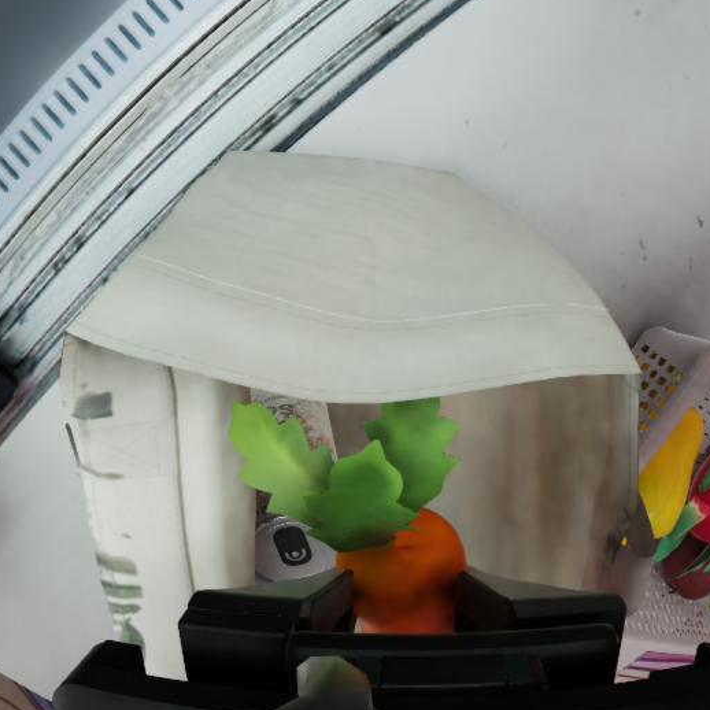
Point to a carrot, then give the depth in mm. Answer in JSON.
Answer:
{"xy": [366, 517], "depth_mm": 134}

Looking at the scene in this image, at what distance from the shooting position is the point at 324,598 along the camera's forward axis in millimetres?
110

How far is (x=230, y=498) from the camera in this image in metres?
0.205

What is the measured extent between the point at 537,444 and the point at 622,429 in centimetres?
12.7

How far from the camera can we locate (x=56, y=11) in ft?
0.949

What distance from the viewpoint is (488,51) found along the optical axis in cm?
33.0

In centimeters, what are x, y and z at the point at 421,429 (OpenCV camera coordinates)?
(1.7, 1.9, 15.4)

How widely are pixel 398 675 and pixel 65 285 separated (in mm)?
352

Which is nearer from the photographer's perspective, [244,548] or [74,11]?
[244,548]

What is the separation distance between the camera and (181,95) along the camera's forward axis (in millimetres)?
323

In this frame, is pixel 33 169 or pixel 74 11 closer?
pixel 74 11

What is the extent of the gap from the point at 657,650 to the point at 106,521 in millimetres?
489

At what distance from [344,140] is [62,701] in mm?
326

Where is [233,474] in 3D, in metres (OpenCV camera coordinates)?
(-0.041, 0.041, 0.202)

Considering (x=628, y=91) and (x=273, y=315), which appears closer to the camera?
(x=273, y=315)

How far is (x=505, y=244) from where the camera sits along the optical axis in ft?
0.655

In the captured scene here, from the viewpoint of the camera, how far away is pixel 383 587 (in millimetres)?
153

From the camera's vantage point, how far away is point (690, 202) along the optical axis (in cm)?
39.1
